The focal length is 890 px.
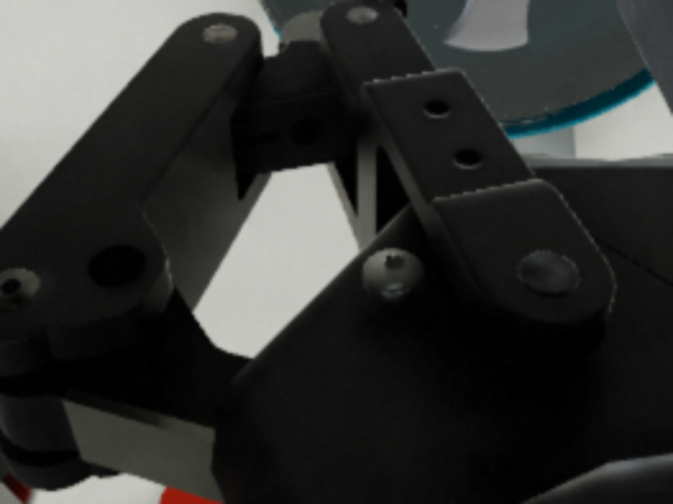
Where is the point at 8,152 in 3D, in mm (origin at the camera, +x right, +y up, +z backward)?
(-99, 30, -265)

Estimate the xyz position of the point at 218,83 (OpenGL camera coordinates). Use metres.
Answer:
(-0.015, 0.021, -0.109)

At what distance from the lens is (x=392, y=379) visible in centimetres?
7.9

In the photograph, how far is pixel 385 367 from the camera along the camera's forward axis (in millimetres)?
80

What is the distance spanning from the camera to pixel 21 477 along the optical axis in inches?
3.80

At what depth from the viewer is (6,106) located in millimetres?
253

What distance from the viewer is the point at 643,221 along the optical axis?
9.3cm

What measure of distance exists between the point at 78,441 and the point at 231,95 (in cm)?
4.5

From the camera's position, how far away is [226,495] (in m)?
0.08

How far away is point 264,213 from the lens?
0.28m

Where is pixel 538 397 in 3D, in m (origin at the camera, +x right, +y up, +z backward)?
(0.017, -0.012, -0.077)

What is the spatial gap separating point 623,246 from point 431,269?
1.9cm

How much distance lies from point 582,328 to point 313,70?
63mm

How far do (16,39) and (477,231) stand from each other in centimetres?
19.5

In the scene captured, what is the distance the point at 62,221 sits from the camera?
9.1cm

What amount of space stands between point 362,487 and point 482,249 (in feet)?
0.07

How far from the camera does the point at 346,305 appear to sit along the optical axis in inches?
3.37
